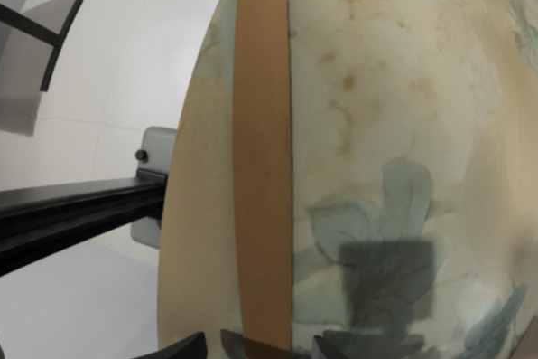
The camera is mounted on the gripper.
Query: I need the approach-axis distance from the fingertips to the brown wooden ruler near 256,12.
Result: 0.9 cm
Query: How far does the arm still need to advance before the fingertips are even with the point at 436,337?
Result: 1.2 cm
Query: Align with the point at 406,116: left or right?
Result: Right
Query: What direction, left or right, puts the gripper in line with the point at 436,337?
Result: Right
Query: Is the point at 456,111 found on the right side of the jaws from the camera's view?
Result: Yes
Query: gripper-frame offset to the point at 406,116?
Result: Right 7.0 cm / up 10.7 cm / forward 1.1 cm
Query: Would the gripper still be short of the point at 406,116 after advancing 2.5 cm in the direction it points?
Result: No
